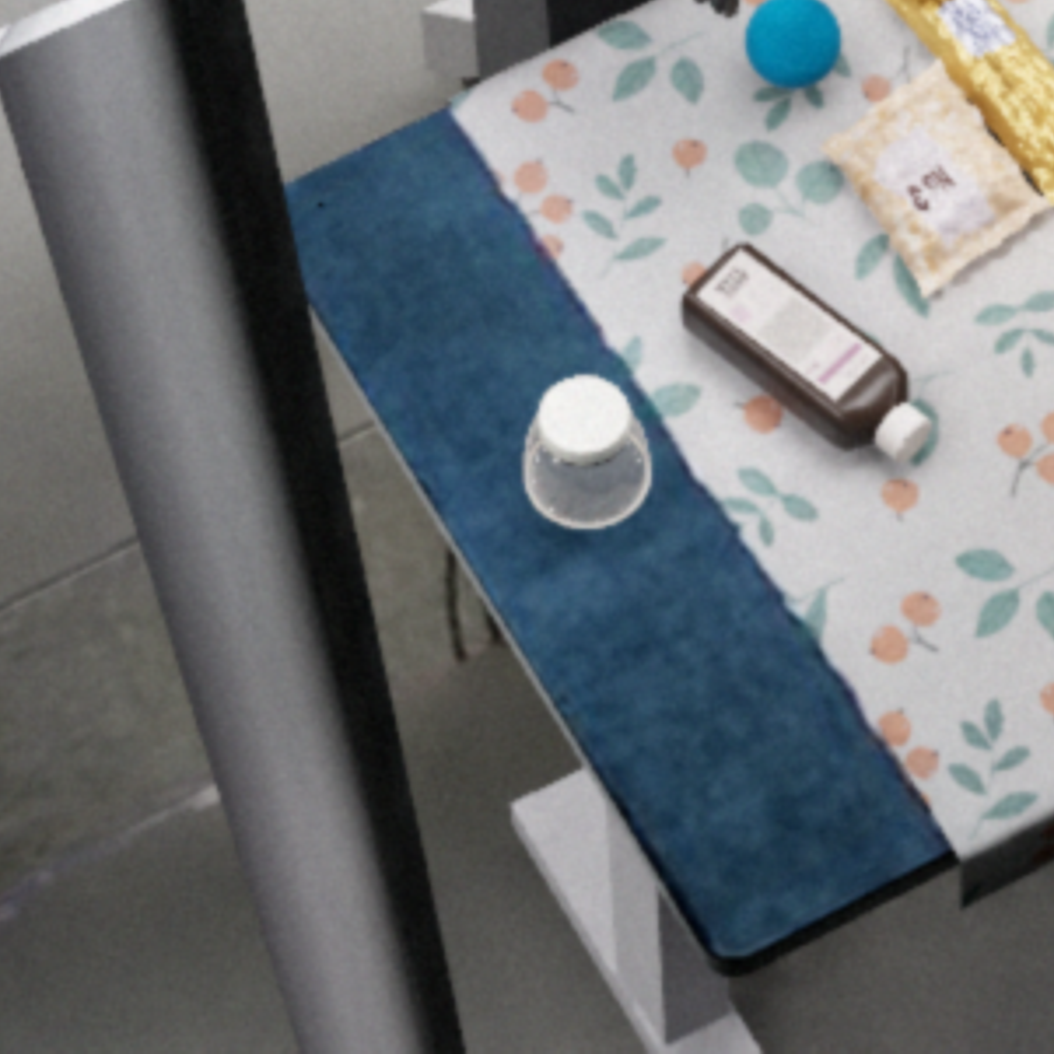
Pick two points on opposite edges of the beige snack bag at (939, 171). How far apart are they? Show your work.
True size ≈ 8.6 cm
Endpoints: (875, 219), (987, 137)
Size in the image = √((987 - 875)² + (219 - 137)²) = 139 px
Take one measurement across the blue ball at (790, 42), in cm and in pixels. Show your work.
True size ≈ 5.7 cm
Endpoints: (746, 42), (839, 42)
Size in the image = 839 - 746 = 93 px
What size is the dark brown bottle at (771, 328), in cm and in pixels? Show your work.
True size ≈ 14.7 cm
Endpoints: (701, 273), (885, 419)
Size in the image = √((885 - 701)² + (419 - 273)²) = 235 px
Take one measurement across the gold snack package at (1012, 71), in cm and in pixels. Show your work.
True size ≈ 5.3 cm
Endpoints: (974, 104), (1039, 50)
Size in the image = √((1039 - 974)² + (104 - 50)²) = 85 px
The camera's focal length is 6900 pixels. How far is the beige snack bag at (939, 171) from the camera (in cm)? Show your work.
Distance from the camera = focal length × true size / size in the image = 6900 × 8.6 / 139 = 426.9 cm
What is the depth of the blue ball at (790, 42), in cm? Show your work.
Distance from the camera = focal length × true size / size in the image = 6900 × 5.7 / 93 = 422.9 cm
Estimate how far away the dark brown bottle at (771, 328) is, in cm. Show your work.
Distance from the camera = focal length × true size / size in the image = 6900 × 14.7 / 235 = 431.6 cm
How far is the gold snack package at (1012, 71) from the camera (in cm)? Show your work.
Distance from the camera = focal length × true size / size in the image = 6900 × 5.3 / 85 = 430.2 cm
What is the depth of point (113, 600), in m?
4.882
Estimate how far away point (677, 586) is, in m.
4.065
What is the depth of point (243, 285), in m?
3.248
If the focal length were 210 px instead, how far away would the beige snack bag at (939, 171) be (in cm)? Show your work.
Distance from the camera = focal length × true size / size in the image = 210 × 8.6 / 139 = 13.0 cm
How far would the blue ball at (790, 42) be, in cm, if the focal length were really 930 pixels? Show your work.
Distance from the camera = focal length × true size / size in the image = 930 × 5.7 / 93 = 57.0 cm
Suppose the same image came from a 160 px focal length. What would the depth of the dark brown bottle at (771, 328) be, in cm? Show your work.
Distance from the camera = focal length × true size / size in the image = 160 × 14.7 / 235 = 10.0 cm
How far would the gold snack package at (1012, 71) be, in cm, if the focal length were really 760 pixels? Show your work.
Distance from the camera = focal length × true size / size in the image = 760 × 5.3 / 85 = 47.4 cm
